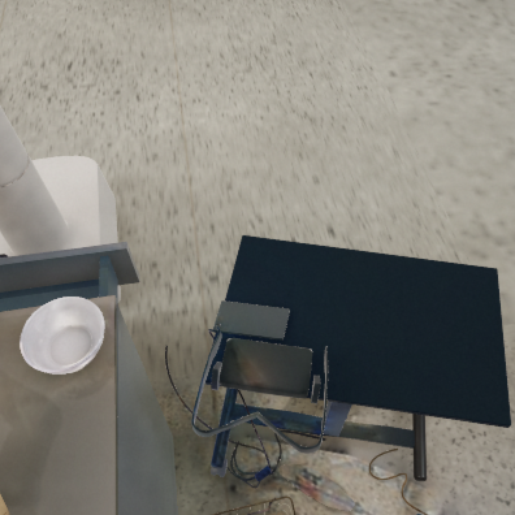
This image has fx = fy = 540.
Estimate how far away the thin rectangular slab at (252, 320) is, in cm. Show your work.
Physical size ≈ 15.0 cm
Edges: (217, 316), (287, 324)
Apparent size = √((287 − 217)² + (324 − 316)²) = 70 px
Depth = focal length × physical size / apparent size = 540 × 15.0 / 70 = 115.7 cm
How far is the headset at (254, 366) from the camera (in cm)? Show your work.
Physical size ≈ 18.2 cm
Edges: (215, 363), (310, 372)
Apparent size = √((310 − 215)² + (372 − 363)²) = 95 px
Depth = focal length × physical size / apparent size = 540 × 18.2 / 95 = 103.5 cm
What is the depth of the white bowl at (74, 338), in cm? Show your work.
Physical size ≈ 12.9 cm
Edges: (44, 371), (81, 297)
Apparent size = √((81 − 44)² + (371 − 297)²) = 83 px
Depth = focal length × physical size / apparent size = 540 × 12.9 / 83 = 83.9 cm
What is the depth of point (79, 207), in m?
1.801
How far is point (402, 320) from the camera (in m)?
1.161
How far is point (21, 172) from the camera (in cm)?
139.0
